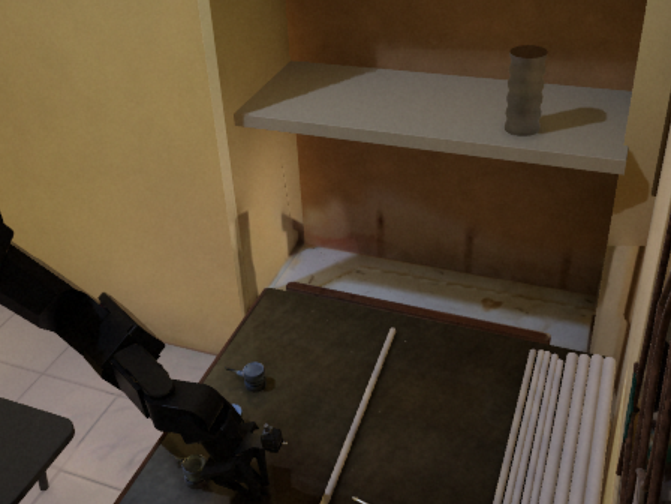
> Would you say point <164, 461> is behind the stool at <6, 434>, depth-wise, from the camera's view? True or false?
false
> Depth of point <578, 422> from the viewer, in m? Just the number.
1.4
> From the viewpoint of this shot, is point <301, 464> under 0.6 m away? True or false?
false
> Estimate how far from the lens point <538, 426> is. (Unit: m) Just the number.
1.4
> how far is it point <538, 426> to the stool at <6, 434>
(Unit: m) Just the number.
1.4
